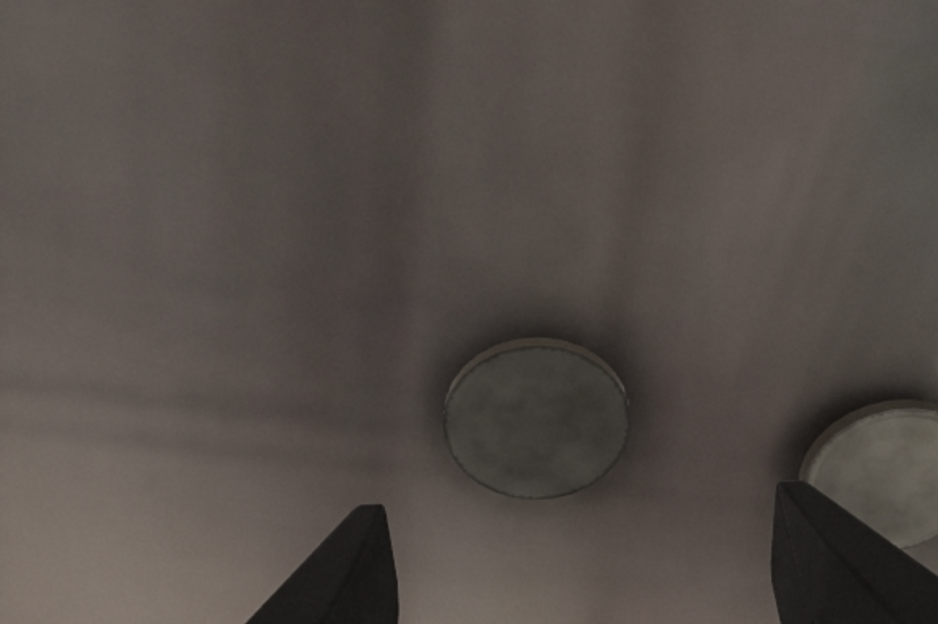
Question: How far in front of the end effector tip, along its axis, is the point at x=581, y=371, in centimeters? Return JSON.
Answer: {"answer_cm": 2.3}

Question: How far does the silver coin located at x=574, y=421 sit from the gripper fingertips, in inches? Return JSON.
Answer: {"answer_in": 0.9}

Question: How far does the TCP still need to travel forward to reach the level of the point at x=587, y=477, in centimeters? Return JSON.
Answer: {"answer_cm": 2.3}

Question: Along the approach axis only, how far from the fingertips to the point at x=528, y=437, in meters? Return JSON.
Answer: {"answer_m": 0.023}

